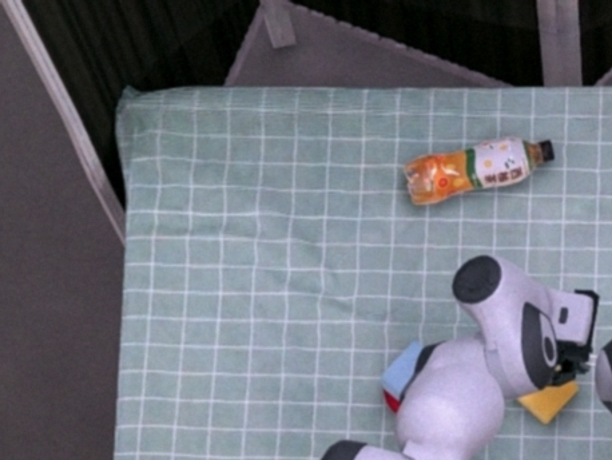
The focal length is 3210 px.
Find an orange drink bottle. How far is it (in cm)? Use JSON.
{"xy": [512, 159], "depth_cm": 442.4}
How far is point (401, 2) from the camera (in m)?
4.921
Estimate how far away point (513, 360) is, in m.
4.001
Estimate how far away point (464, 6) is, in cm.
482.2
